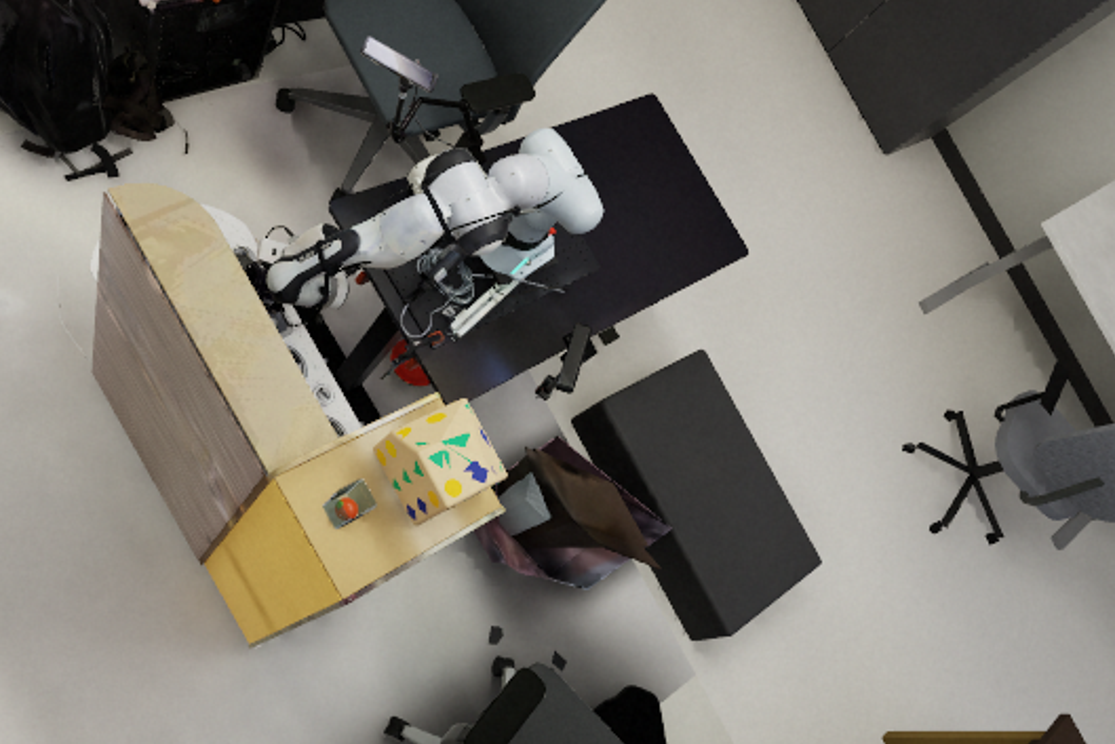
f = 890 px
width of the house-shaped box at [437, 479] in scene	0.21 m
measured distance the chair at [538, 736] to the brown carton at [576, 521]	0.58 m
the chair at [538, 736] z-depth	2.35 m
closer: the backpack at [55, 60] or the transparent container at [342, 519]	the transparent container
